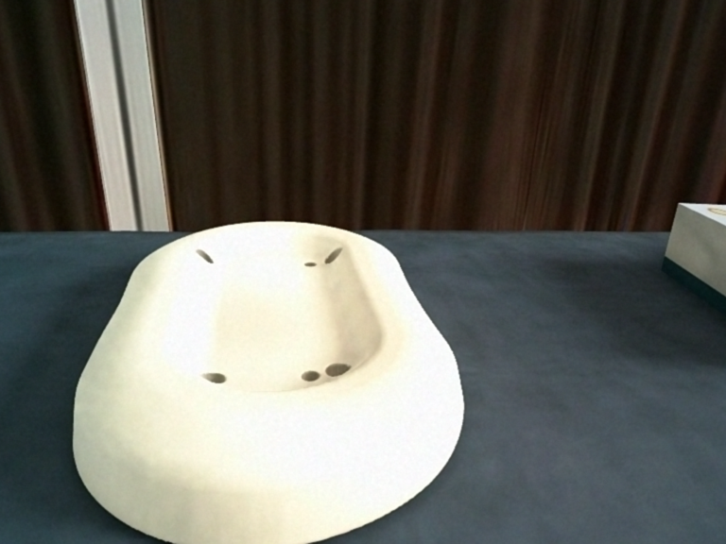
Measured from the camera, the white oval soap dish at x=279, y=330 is 0.167 m away.
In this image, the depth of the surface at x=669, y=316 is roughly 0.217 m.
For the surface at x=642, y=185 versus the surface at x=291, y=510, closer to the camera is the surface at x=291, y=510.
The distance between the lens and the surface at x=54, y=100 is 0.398 m.
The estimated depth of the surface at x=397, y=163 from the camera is 0.425 m.
